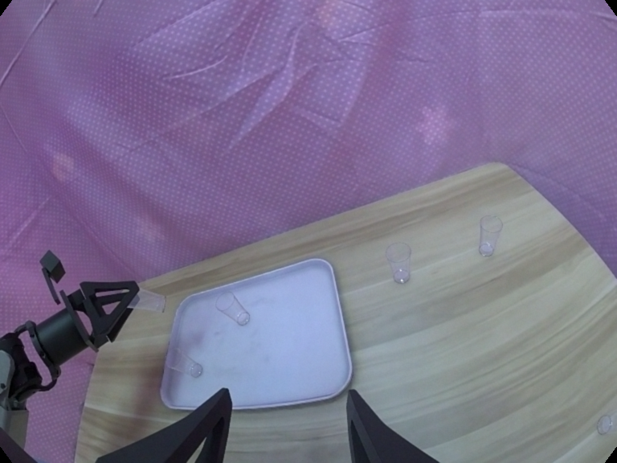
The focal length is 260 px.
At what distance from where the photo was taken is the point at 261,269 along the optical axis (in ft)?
1.508

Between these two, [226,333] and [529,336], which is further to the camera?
[226,333]

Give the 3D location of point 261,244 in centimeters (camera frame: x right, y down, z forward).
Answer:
(-9.4, 2.7, 51.2)

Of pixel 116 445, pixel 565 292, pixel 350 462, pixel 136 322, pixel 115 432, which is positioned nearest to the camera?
pixel 350 462

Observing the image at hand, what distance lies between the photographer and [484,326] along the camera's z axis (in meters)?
0.247

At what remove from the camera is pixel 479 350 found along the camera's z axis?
23.1 centimetres

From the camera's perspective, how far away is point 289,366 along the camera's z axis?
0.304 metres

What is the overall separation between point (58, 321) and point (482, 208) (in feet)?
2.069

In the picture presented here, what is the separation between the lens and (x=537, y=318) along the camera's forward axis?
8.53 inches

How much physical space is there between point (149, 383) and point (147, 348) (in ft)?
0.270

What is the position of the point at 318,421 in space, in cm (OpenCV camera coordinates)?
(1.1, 21.7, 24.1)

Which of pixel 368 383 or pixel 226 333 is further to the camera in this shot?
pixel 226 333

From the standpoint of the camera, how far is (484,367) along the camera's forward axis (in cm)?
21.3

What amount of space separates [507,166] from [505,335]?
0.367 meters

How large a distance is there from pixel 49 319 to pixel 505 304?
55.8 centimetres

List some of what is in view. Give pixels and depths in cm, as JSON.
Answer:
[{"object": "clear shot glass", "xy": [231, 301], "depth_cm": 37.6}]

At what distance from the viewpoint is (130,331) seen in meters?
0.457

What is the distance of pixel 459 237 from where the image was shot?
0.353 metres
